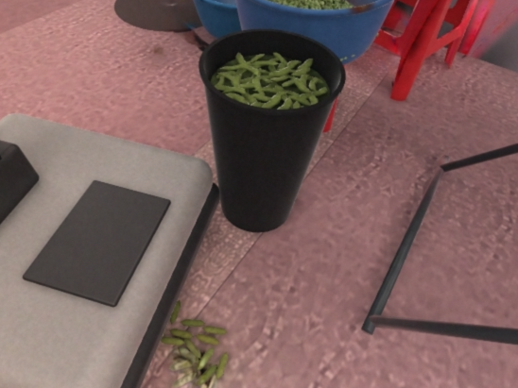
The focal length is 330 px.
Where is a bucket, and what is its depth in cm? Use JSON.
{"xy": [264, 166], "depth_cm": 58.7}
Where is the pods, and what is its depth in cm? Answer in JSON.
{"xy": [191, 354], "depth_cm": 62.4}
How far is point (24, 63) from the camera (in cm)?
113.6
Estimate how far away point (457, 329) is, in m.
0.533
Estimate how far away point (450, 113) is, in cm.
111.6
